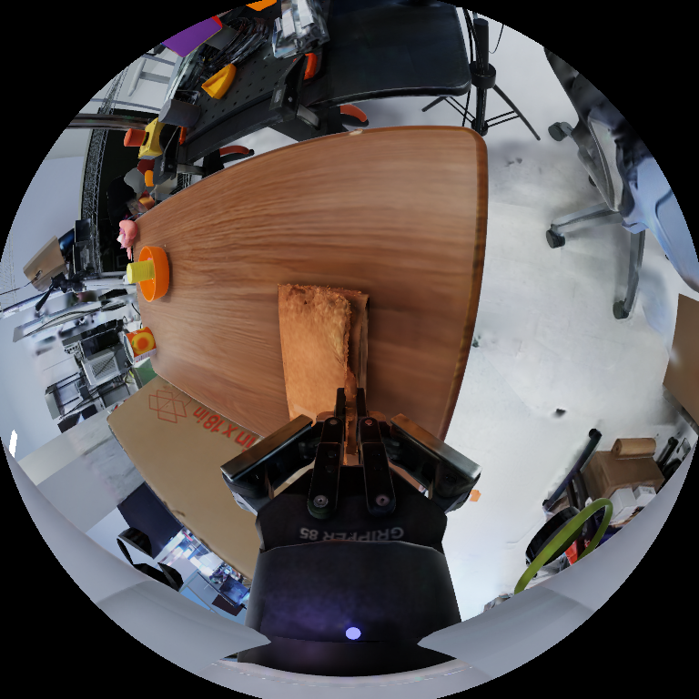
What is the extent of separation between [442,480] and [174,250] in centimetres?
40.1

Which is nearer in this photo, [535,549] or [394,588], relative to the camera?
[535,549]

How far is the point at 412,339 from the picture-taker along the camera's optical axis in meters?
0.183

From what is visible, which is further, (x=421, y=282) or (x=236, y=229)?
(x=236, y=229)

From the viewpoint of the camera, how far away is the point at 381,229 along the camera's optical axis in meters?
0.163

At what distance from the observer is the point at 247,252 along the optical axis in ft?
0.724

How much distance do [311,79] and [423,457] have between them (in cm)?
37.7

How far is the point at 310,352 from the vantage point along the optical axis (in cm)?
20.8

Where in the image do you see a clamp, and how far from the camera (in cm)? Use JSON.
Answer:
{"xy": [293, 81], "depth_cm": 14.5}

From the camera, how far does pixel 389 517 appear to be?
8.5 cm

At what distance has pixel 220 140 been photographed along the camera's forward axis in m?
0.234

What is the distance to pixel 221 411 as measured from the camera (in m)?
0.347

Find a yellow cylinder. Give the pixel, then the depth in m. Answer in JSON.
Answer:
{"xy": [136, 268], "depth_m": 0.240}

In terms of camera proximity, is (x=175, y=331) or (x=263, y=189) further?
(x=175, y=331)

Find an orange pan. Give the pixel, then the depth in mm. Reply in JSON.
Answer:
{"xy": [157, 288], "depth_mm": 279}

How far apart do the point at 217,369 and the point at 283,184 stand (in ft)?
0.820

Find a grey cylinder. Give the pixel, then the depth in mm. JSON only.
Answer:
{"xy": [190, 120], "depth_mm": 214}

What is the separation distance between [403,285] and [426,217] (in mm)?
52

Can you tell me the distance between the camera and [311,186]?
0.171 m

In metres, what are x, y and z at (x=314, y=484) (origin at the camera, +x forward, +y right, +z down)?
(0.096, -0.015, 0.059)

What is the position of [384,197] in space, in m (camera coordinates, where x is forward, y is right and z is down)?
(0.153, 0.025, -0.109)
